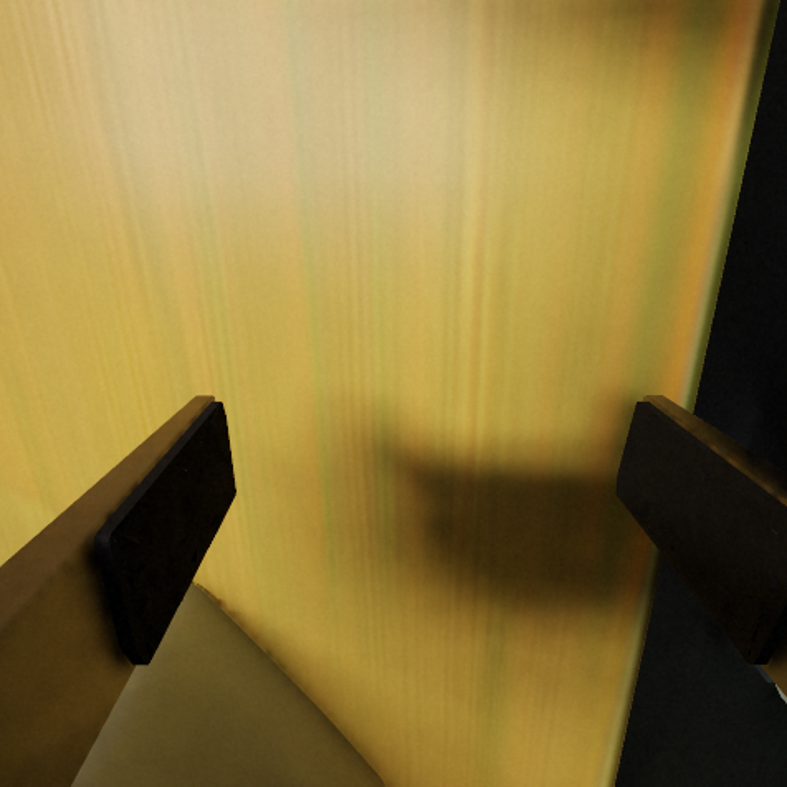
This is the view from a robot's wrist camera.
From the end effector fingertips to point [260, 746] it is 7 inches.
Aiming the end effector at point [731, 156] requires, in the camera image, a move up.
The remaining forward travel before the fingers are even with point [260, 741] is 1 inch.
The fingertips would draw even with point [731, 156] after a forward move of 3 inches.
